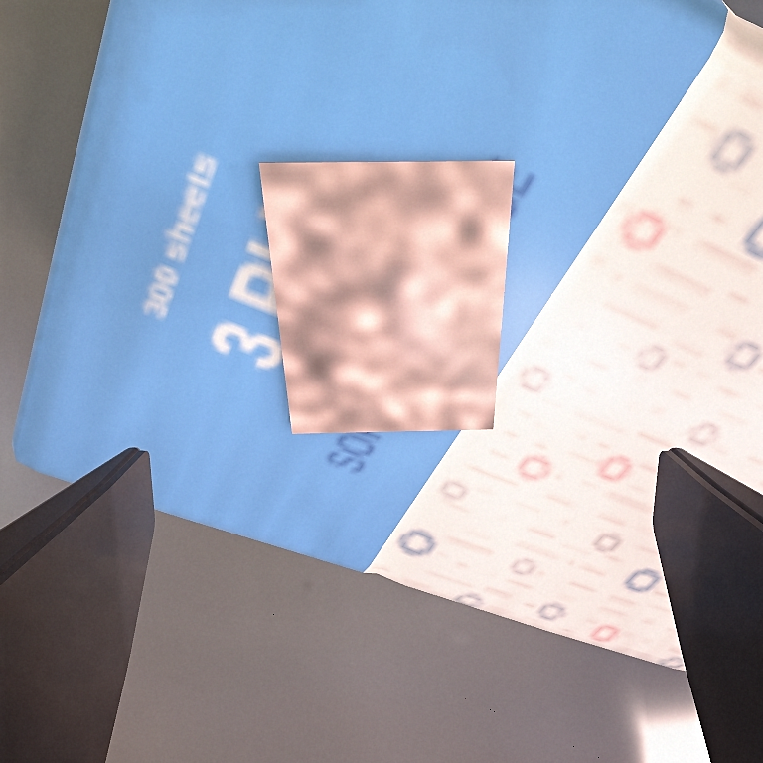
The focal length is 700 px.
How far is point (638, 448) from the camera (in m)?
0.165
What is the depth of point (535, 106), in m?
0.122
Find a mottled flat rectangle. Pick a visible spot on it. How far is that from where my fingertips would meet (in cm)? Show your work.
Where the fingertips would meet: at (404, 489), depth ≈ 9.7 cm
Mottled flat rectangle: at (365, 312), depth ≈ 13.9 cm
Forward = object depth - fingertip depth = 13.9 - 9.7 = 4.2 cm
Right of the fingertips ≈ -0.6 cm
Down from the fingertips ≈ -2.9 cm
Straight-line distance = sqrt(forward^2 + right^2 + down^2) = sqrt(4.2^2 + (-0.6)^2 + (-2.9)^2) = 5.1 cm
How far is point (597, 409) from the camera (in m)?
0.158
